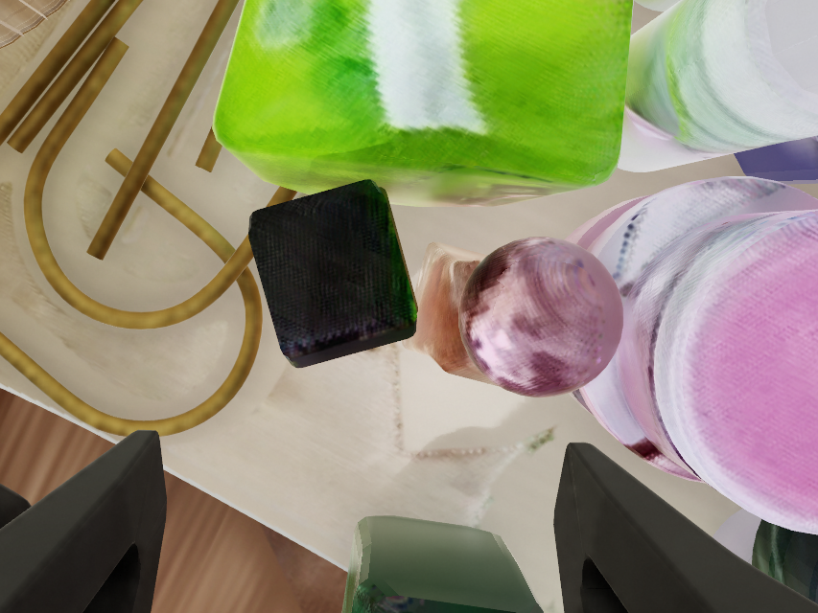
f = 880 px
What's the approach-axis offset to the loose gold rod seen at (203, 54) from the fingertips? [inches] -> 6.9 in along the approach axis.
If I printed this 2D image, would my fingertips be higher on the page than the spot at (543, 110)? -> No.
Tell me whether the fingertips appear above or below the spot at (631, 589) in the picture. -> The fingertips appear above the spot at (631, 589) in the picture.
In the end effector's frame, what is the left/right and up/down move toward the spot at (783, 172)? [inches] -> The sideways and vertical offset from the gripper's axis to the spot at (783, 172) is 4.7 in right and 0.7 in down.
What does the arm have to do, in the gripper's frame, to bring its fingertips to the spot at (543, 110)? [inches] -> The spot at (543, 110) is 1.4 in right, 0.8 in up and 3.5 in forward.
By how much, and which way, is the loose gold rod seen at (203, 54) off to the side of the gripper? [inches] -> Close to 1.9 in left.
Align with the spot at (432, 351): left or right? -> Right, that's it.
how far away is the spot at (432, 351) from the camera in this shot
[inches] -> It's about 8.9 in away.
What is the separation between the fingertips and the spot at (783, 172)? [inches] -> Looks like 7.5 in.
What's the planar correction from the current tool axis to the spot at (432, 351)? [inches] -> In the gripper frame, pointing the fingers straight at the spot at (432, 351) calls for a shift of 0.7 in right and 1.8 in down.
